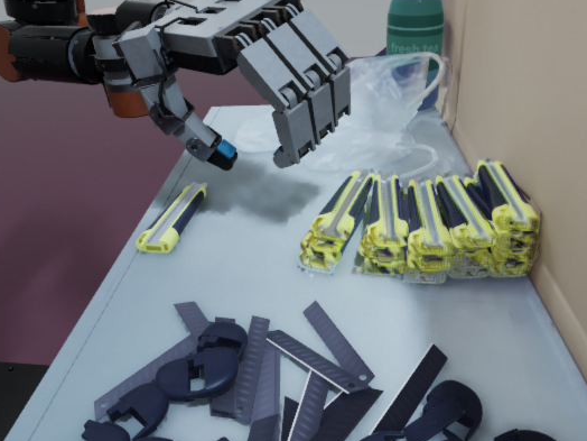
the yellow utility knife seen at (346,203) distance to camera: 0.52 m.
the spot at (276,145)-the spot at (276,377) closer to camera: The spot at (276,377).
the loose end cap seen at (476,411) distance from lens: 0.34 m.
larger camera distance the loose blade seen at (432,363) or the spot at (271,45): The spot at (271,45).
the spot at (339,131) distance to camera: 0.77 m.
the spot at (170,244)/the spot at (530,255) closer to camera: The spot at (530,255).
